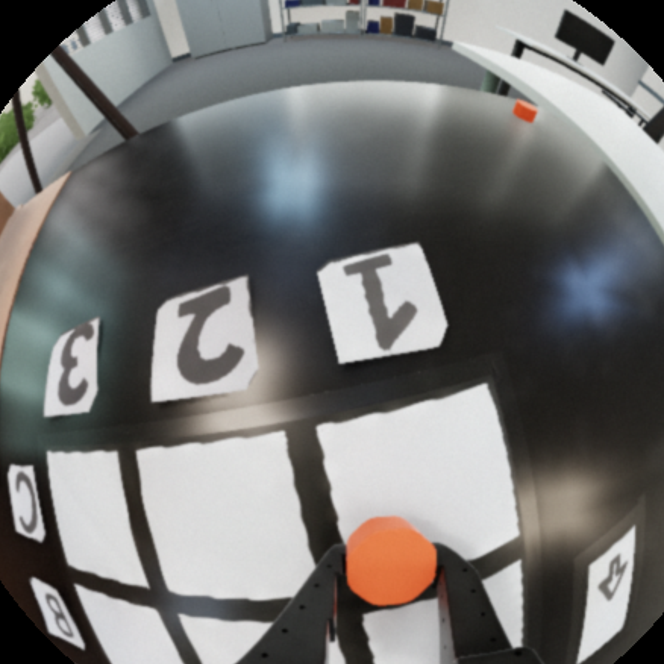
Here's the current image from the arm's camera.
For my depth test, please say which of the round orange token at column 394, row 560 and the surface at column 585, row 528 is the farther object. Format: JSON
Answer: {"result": "surface at column 585, row 528"}
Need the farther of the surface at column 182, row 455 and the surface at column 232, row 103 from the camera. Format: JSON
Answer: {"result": "surface at column 232, row 103"}
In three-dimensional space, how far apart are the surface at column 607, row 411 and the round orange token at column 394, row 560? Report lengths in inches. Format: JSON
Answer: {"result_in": 6.3}
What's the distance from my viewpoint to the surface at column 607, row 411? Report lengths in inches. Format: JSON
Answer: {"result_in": 4.5}
